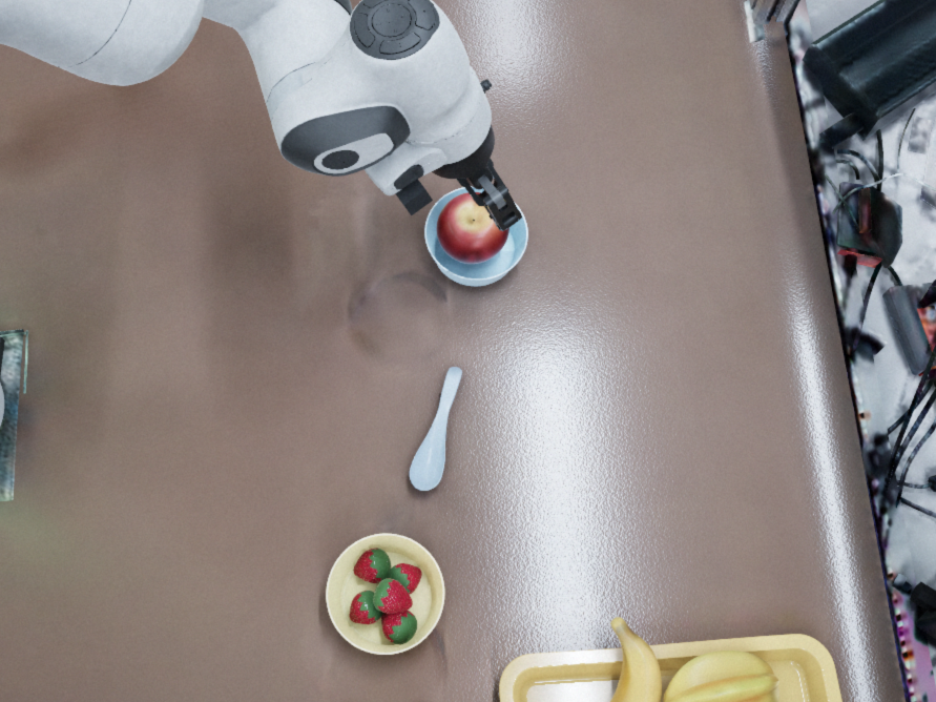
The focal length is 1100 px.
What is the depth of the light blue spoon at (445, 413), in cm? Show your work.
Real size: about 14.4 cm
Edges: (420, 489), (460, 368)
Size in pixels = sqrt((460 - 420)^2 + (489 - 368)^2) = 127 px
Distance from the camera = focal length * real size / size in pixels = 1100 * 14.4 / 127 = 124.7 cm
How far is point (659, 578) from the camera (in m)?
1.15
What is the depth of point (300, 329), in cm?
125.3
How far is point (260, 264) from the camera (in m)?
1.28
